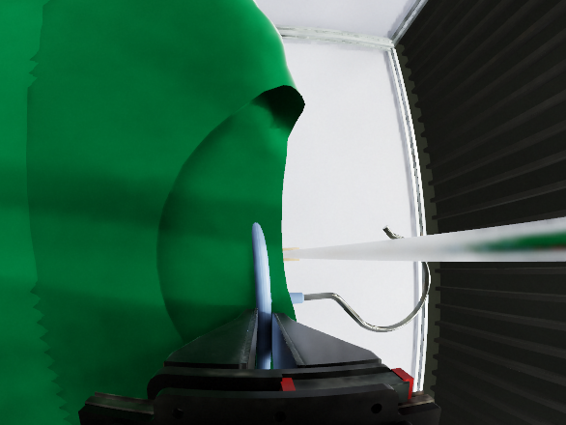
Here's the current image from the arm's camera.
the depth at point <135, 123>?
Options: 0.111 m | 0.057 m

0.111 m

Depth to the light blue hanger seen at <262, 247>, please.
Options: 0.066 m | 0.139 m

0.139 m

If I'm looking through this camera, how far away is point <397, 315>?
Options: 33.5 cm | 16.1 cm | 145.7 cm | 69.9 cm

69.9 cm

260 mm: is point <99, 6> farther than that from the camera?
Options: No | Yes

No

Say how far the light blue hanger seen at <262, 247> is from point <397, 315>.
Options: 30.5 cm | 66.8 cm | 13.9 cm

66.8 cm

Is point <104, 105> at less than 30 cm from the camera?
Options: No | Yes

Yes

